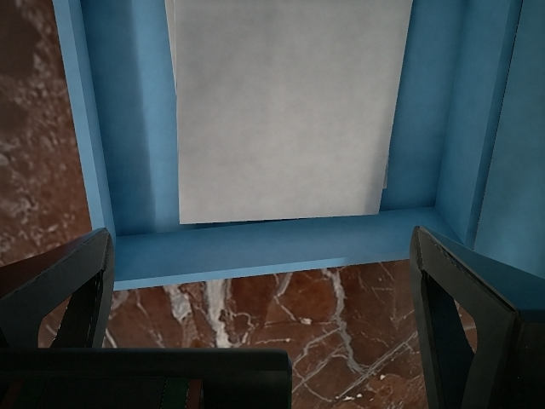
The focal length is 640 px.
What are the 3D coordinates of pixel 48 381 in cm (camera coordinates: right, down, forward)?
(-3.4, 2.7, 9.6)

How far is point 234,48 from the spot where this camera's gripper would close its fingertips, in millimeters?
64

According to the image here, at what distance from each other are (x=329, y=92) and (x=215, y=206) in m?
0.058

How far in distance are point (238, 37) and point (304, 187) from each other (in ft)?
0.200

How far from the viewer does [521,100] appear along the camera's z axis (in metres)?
0.200

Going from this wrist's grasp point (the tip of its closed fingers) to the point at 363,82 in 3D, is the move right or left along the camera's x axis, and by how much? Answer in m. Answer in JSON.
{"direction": "right", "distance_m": 0.034}

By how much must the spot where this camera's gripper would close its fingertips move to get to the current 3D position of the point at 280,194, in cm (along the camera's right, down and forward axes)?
(0.6, -1.6, 4.8)

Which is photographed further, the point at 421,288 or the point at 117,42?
the point at 117,42

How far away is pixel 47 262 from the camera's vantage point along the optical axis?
5.52 inches

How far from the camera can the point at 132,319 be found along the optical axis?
269 millimetres

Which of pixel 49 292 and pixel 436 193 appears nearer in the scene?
pixel 49 292

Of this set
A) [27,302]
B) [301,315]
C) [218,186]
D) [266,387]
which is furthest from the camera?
[301,315]

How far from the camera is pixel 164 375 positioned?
3.83 inches

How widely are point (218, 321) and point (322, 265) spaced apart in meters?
0.070

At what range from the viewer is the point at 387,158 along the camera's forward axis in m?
0.233

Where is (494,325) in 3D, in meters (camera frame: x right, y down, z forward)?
(0.041, 0.023, 0.119)

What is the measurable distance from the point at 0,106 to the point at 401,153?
0.476 feet

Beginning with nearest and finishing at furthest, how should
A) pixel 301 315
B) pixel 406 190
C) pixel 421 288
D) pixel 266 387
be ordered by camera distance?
pixel 266 387, pixel 421 288, pixel 406 190, pixel 301 315

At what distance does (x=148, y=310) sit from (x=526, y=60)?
17.4cm

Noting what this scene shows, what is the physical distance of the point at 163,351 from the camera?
0.100 metres

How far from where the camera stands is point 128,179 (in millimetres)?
230

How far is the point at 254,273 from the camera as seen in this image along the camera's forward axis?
226 mm

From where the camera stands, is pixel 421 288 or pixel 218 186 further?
pixel 218 186

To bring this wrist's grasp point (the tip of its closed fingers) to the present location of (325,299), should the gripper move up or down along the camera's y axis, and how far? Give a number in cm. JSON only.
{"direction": "down", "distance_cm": 3.0}

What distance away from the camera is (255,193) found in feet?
0.757

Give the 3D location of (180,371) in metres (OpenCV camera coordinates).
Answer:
(-0.014, 0.026, 0.097)

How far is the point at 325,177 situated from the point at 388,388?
141mm
